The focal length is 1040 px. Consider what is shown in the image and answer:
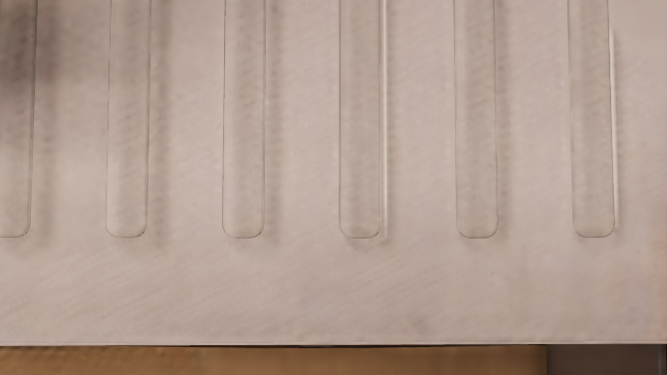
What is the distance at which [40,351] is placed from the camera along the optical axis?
25.4cm

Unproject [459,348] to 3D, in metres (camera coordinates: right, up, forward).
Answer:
(0.031, -0.039, 0.255)

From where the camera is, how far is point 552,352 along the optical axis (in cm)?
25.0

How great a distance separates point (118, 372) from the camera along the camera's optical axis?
0.253 meters

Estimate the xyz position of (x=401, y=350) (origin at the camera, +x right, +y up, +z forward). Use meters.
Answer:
(0.017, -0.040, 0.255)

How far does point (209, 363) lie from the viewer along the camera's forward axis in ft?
0.833

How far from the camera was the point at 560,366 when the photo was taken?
241 millimetres

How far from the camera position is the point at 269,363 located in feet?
0.834

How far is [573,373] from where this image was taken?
0.755ft

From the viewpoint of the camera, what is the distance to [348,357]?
255 millimetres

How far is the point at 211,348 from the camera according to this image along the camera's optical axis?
255mm
